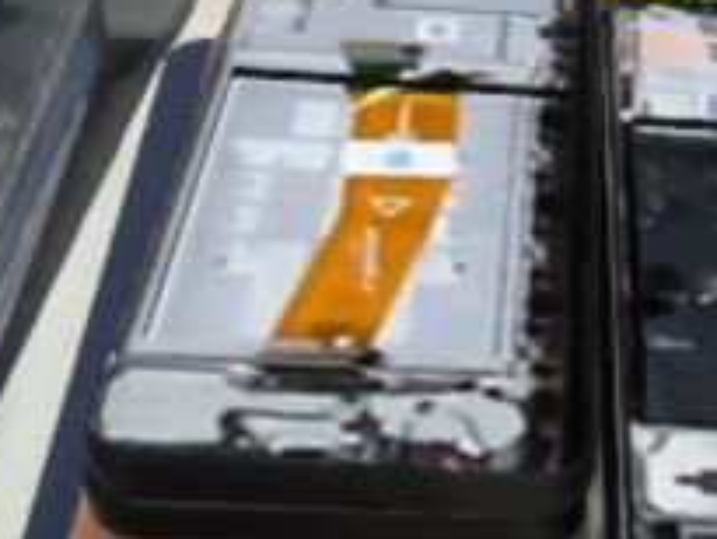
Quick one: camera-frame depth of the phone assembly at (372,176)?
11.1 inches
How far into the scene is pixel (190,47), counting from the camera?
14.1 inches
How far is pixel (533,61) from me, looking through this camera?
12.1 inches
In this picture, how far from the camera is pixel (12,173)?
12.5 inches
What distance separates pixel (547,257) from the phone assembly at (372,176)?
1.4 inches
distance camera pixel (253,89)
12.0 inches
